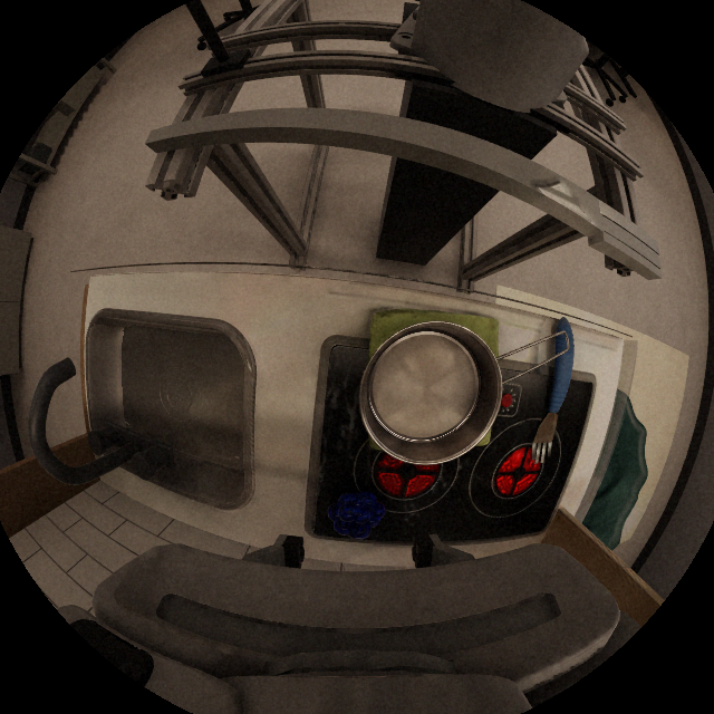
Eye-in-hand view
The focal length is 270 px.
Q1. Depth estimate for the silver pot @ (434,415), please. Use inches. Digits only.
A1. 7.9

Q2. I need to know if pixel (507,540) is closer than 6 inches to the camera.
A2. No

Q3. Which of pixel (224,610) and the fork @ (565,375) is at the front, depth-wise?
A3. pixel (224,610)

